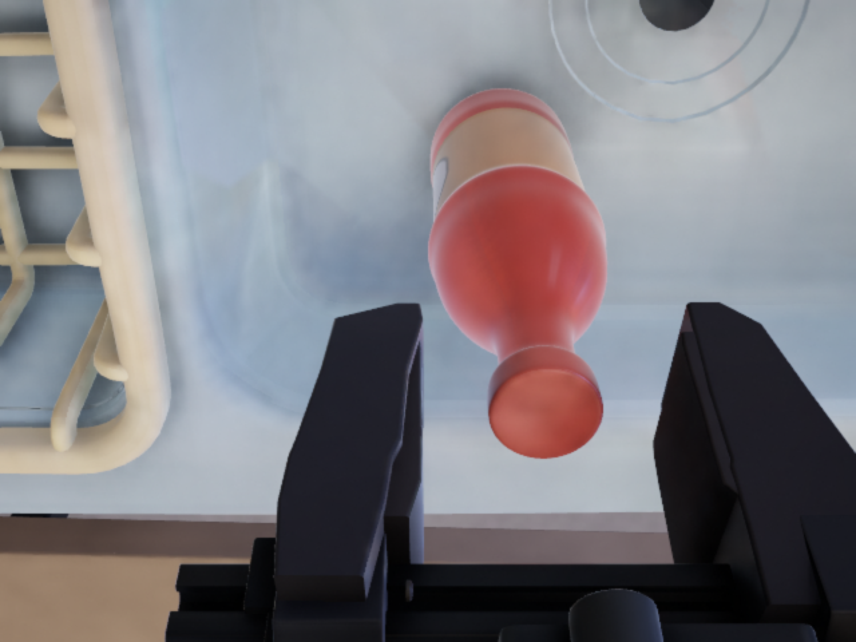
> How deep is the yellow dish rack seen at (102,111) relative to the fingertips, in the gripper's pointing direction? Use cm. Digits only.
4.2
> how far is the yellow dish rack off the gripper centerline, left or right? Use cm. Digits only. Count right as positive.
-7.3
> If the gripper were to line up with point (278,270), would it shift left or right?
left
> How far forward until the jaws are level with point (573,30)? Use cm. Digits only.
10.5
> On which side, left or right, of the fingers is point (573,30)?
right
> Looking at the image, how far left or right of the fingertips is point (629,407)? Use cm. Digits only. Positive means right.
2.7
